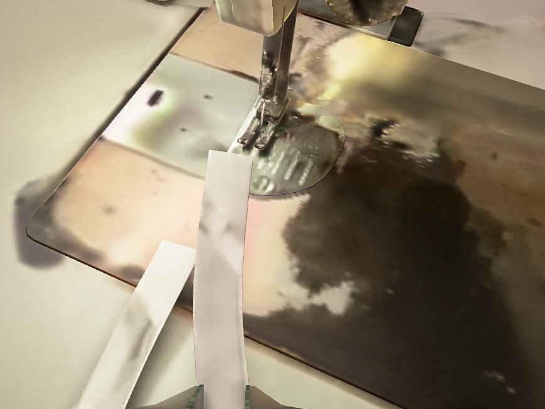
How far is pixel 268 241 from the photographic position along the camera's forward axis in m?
0.196

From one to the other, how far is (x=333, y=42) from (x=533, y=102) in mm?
104

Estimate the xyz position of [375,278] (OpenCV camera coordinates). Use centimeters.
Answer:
(3.9, 2.8, 19.1)

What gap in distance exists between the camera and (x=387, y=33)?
0.885 ft

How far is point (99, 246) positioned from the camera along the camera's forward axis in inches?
7.42

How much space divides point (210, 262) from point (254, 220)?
0.061 meters

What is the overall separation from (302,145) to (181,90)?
0.065 m

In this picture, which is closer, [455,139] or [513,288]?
[513,288]

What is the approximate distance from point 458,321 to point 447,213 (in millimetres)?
47

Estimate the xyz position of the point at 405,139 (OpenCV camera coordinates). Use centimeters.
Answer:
(6.1, -3.0, 23.2)

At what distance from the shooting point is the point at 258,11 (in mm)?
155

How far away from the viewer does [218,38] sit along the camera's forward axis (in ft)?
0.853

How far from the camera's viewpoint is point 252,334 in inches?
6.90

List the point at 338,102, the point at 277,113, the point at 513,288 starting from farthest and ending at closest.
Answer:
the point at 338,102 → the point at 277,113 → the point at 513,288

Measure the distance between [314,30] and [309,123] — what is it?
6.8cm

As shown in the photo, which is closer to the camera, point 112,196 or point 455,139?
point 112,196

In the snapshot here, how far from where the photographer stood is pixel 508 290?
19.4cm

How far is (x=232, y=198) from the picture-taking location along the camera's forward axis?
0.148 m

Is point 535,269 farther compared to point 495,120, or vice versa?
point 495,120

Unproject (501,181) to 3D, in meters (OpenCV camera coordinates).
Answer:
(0.100, -0.010, 0.223)

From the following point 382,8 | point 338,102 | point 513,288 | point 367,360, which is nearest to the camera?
point 382,8

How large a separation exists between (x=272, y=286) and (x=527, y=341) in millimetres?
93

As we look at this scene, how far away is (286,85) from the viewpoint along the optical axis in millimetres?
215
